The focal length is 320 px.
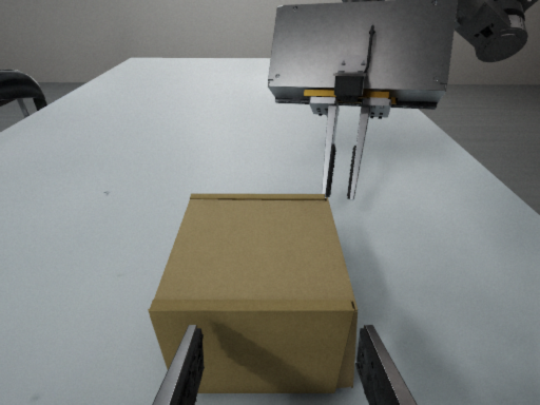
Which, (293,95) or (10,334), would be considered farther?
(293,95)

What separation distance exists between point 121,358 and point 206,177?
24.5 centimetres

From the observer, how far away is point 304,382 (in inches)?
7.64

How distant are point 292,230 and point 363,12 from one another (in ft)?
0.757

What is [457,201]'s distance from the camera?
0.379m

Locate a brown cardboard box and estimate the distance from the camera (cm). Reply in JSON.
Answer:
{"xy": [251, 295], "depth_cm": 16.4}

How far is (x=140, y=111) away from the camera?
0.632 m

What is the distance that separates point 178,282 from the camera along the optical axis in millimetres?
171

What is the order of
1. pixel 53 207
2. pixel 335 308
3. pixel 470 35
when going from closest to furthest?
pixel 335 308
pixel 53 207
pixel 470 35

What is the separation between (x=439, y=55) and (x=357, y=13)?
0.280ft

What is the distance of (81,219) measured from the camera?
0.348 meters

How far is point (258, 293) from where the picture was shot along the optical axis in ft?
0.543

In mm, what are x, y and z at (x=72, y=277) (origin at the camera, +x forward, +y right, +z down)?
(281, -171, 65)

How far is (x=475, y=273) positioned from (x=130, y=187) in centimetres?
38.3

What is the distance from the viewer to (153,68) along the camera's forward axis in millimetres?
936

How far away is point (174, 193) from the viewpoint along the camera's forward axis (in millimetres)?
391

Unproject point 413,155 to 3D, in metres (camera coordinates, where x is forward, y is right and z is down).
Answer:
(0.478, 0.213, -0.069)

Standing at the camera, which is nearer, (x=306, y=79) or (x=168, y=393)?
(x=168, y=393)
